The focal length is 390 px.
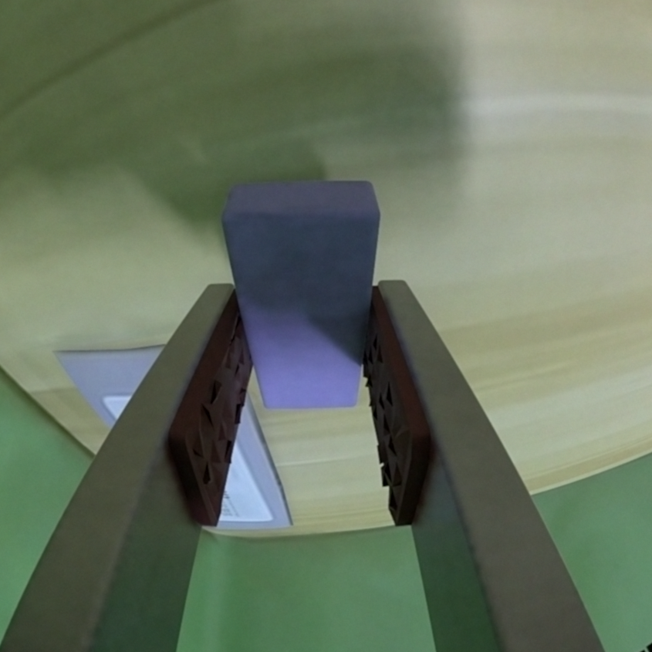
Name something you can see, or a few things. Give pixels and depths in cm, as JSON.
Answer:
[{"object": "purple eraser", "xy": [296, 359], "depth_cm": 7.3}]

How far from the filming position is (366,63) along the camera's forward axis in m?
0.08

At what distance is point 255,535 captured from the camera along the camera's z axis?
0.34 metres

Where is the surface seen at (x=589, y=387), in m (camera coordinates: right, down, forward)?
(0.145, 0.036, 0.183)

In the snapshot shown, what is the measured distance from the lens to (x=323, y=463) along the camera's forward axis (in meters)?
0.22

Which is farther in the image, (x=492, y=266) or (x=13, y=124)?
(x=492, y=266)

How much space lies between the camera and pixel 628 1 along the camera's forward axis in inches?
2.26

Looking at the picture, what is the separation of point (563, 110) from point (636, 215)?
0.06m

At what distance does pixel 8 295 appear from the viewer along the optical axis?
12.4cm

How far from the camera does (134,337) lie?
0.466 feet

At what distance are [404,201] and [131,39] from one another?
3.37 inches

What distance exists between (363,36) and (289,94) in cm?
2.3

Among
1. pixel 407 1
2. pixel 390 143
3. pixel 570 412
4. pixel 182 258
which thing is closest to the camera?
pixel 407 1

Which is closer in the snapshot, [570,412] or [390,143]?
[390,143]

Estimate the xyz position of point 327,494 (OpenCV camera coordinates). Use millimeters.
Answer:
(1, 118, 259)

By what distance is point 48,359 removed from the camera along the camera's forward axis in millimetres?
152

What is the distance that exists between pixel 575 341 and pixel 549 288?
42mm

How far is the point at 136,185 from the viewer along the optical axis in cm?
9.8
